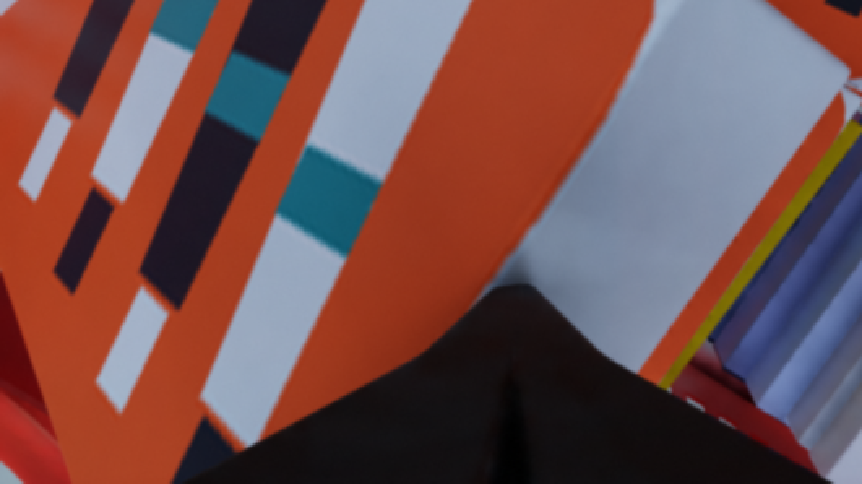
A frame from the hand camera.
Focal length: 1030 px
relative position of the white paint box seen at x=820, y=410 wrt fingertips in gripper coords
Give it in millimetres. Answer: Right: 104 mm; down: 158 mm; forward: 188 mm.
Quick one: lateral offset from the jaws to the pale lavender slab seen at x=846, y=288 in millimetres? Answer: Right: 117 mm.
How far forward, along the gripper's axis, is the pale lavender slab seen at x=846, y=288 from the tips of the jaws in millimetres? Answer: About 216 mm.
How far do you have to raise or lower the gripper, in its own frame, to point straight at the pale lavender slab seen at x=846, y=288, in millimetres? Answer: Down: 126 mm.
